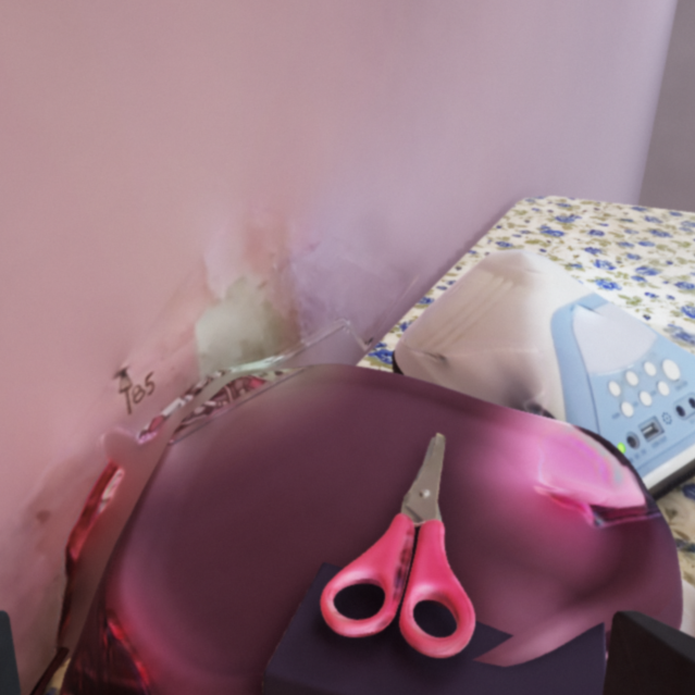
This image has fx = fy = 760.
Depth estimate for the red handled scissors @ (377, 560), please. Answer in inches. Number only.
11.2
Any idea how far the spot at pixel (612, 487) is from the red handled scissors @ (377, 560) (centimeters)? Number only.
12.7
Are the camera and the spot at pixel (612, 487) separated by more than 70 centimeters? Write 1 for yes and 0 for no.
0
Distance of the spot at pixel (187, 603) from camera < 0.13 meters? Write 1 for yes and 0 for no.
0
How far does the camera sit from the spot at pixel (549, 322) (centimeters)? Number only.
49.7
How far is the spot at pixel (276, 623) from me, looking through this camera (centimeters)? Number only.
28.6
